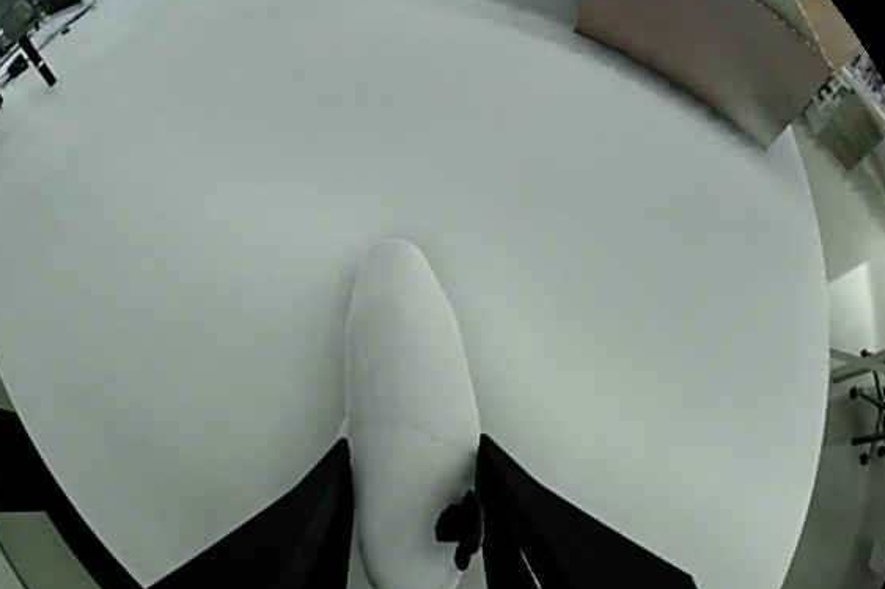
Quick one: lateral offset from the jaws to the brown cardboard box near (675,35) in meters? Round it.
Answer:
0.22 right
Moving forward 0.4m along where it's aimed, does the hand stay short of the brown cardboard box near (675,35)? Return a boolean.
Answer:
False
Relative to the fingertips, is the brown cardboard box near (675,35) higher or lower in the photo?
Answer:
Higher
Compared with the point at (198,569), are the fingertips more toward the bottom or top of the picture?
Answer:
Top
